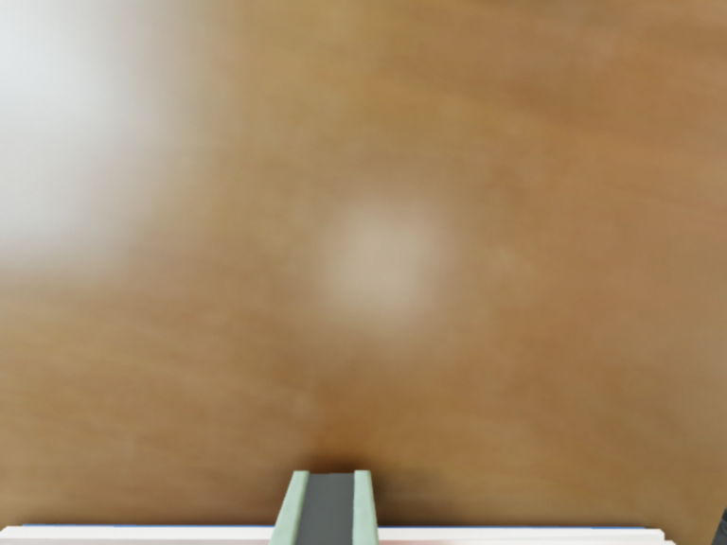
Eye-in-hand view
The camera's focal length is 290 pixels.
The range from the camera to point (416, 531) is 10 centimeters.
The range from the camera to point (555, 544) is 9 centimeters.
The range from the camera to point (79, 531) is 10 centimeters.
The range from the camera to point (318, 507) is 8 centimeters.
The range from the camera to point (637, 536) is 9 centimeters.
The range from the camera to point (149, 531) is 10 centimeters.
